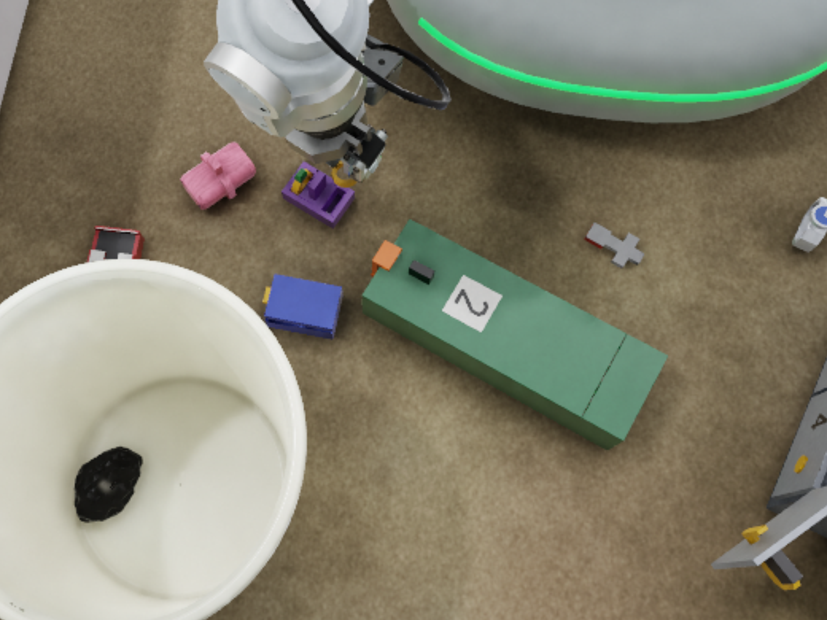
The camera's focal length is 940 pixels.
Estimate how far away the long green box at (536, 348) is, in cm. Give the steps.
Real span ≈ 26.7 cm
Edge pixels: (372, 262), (642, 405)
Span in pixels = sqrt((642 - 372)^2 + (405 - 262)^2) = 306 px
Distance from the camera = focal length * real span / span in pixels = 940 * 26.7 / 306 = 82.0 cm
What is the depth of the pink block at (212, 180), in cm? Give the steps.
Real span ≈ 6.9 cm
Edge pixels: (191, 197), (245, 154)
Span in pixels = sqrt((245 - 191)^2 + (197 - 154)^2) = 69 px
Distance from the camera = focal length * real span / span in pixels = 940 * 6.9 / 69 = 94.0 cm
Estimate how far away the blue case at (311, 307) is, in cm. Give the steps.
Real span ≈ 7.3 cm
Edge pixels: (264, 298), (338, 313)
Span in pixels = sqrt((338 - 264)^2 + (313 - 298)^2) = 76 px
Distance from the camera = focal length * real span / span in pixels = 940 * 7.3 / 76 = 90.3 cm
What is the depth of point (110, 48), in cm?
102.4
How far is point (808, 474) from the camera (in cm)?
76.1
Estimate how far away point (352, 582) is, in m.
0.840
